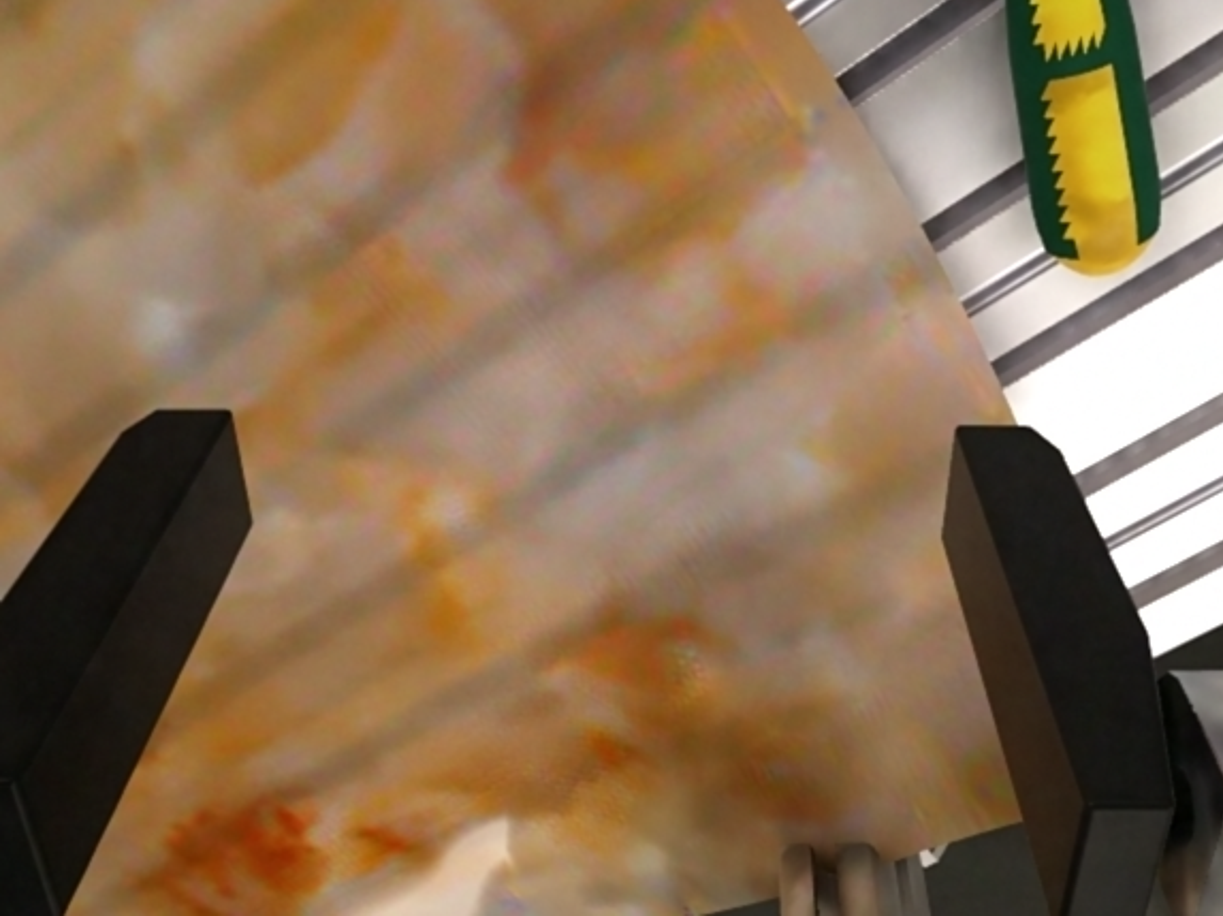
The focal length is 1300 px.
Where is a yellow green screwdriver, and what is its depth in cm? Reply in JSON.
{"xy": [1070, 11], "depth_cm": 25.0}
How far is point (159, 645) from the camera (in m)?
0.123
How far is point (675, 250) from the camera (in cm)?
29.9
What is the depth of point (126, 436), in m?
0.139
